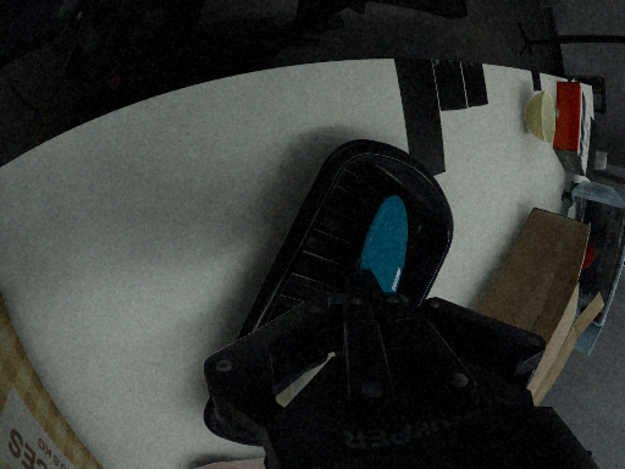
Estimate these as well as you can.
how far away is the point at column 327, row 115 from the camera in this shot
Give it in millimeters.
roughly 182 millimeters
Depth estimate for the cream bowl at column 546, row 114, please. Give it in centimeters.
roughly 33.1 centimeters
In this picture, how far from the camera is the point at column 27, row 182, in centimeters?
roughly 10.2 centimeters
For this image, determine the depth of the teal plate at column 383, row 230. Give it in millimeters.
roughly 202 millimeters
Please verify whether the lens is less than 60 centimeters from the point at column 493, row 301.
yes
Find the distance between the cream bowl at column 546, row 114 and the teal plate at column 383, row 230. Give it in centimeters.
roughly 39.4 centimeters
